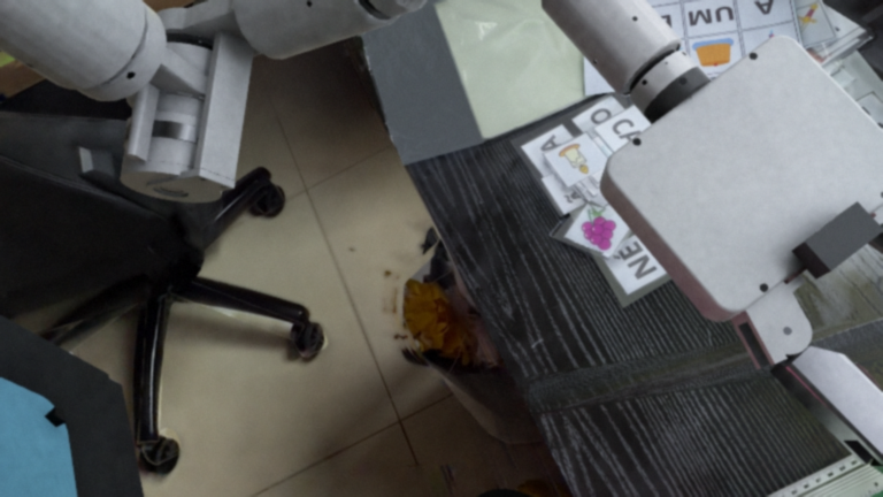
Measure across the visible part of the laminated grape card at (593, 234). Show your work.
Physical size ≈ 6.1 cm
Edge pixels: (566, 219), (621, 249)
Size in the image = sqrt((621 - 566)^2 + (249 - 219)^2) = 63 px
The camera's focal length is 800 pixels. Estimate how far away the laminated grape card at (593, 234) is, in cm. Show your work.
Distance from the camera = focal length * physical size / size in the image = 800 * 6.1 / 63 = 77.5 cm
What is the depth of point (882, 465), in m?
0.47
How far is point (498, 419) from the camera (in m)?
1.31
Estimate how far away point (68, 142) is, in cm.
135.7
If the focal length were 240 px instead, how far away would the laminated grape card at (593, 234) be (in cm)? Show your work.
Distance from the camera = focal length * physical size / size in the image = 240 * 6.1 / 63 = 23.2 cm
